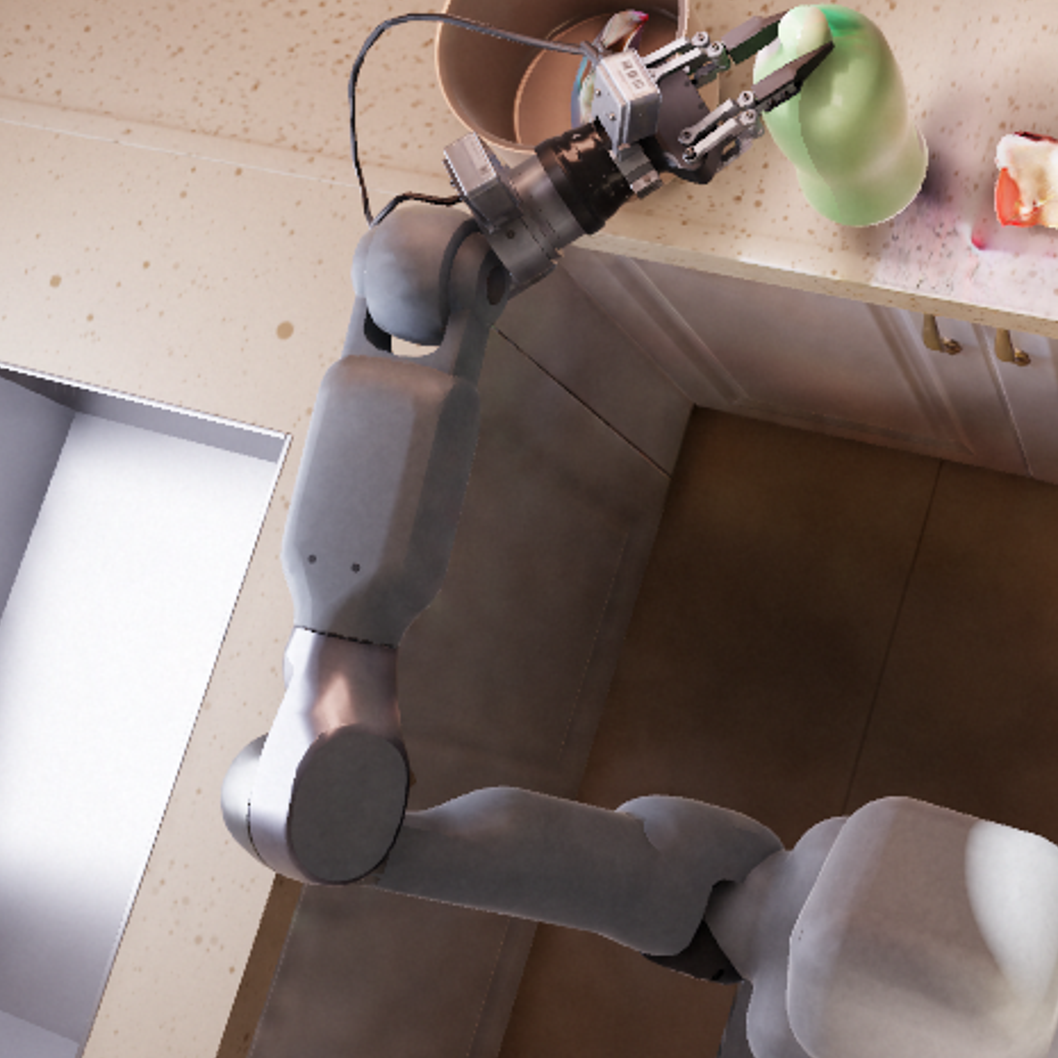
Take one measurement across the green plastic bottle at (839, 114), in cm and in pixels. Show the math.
True size ≈ 9.6 cm
Opposite edges: (777, 145), (904, 82)
Size in the image = √((904 - 777)² + (145 - 82)²) = 142 px
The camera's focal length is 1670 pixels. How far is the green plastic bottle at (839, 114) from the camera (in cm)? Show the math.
Depth = focal length · true size / size in the image = 1670 · 9.6 / 142 = 112.9 cm
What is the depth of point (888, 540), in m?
2.060
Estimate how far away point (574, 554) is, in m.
1.827
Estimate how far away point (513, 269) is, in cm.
109.3
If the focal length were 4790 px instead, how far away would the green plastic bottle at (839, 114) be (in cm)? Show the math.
Depth = focal length · true size / size in the image = 4790 · 9.6 / 142 = 323.8 cm
